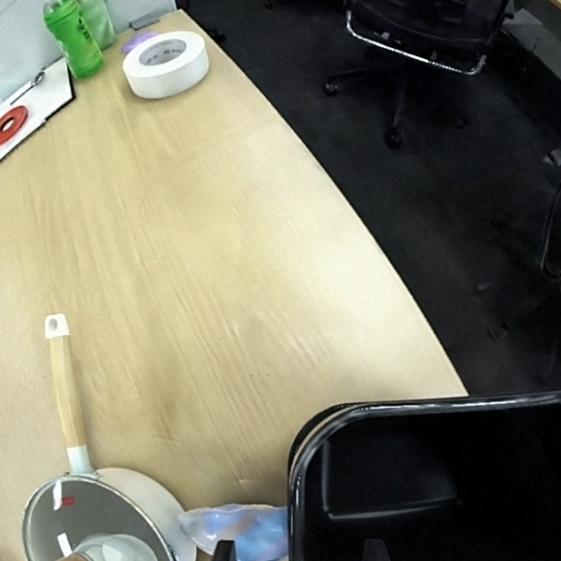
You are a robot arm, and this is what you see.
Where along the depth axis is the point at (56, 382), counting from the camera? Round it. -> 26 cm from the camera.
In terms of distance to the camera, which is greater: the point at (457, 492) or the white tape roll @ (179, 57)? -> It would be the white tape roll @ (179, 57).
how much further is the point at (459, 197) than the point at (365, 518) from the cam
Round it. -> The point at (459, 197) is farther by 105 cm.
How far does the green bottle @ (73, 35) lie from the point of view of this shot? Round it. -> Roughly 44 cm from the viewpoint.
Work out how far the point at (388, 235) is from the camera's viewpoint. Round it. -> Close to 123 cm.
